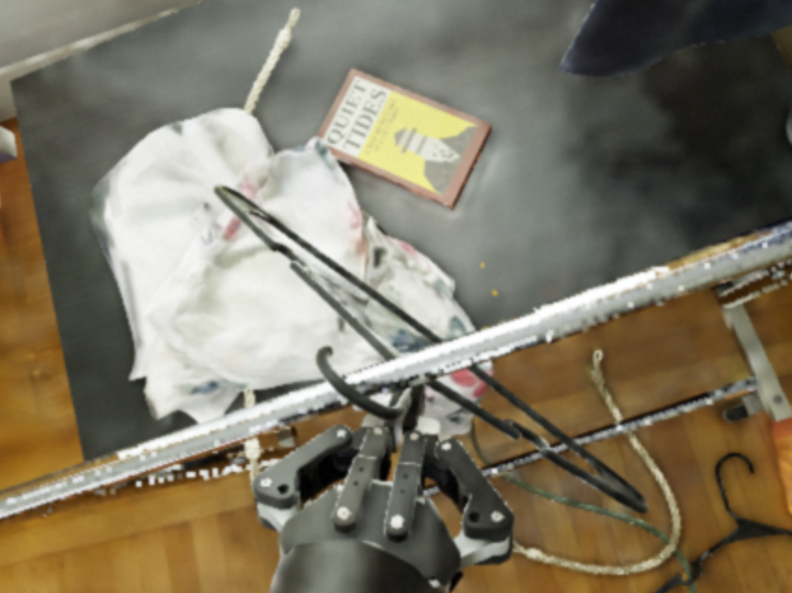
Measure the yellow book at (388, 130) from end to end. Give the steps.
Actual size ≈ 18.6 cm
Endpoints: (332, 105), (472, 167)
Apparent size = √((472 - 332)² + (167 - 105)²) = 153 px
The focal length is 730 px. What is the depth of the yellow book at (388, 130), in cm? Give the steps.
Distance from the camera = focal length × actual size / apparent size = 730 × 18.6 / 153 = 88.7 cm
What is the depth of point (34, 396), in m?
1.39
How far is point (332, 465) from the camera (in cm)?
39.3
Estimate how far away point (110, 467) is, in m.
0.41
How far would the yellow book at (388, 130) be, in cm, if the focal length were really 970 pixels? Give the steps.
Distance from the camera = focal length × actual size / apparent size = 970 × 18.6 / 153 = 117.9 cm
